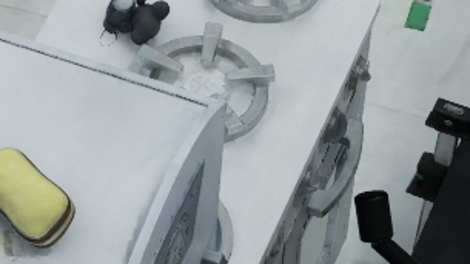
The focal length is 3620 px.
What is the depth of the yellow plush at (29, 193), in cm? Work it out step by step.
Actual span ≈ 4.8 cm
Edge pixels: (5, 219), (46, 176)
Span in pixels = √((46 - 5)² + (219 - 176)²) = 59 px
Distance from the camera = focal length × actual span / span in pixels = 3620 × 4.8 / 59 = 294.5 cm
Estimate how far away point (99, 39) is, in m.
3.596
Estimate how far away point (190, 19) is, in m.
3.621
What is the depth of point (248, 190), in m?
3.475
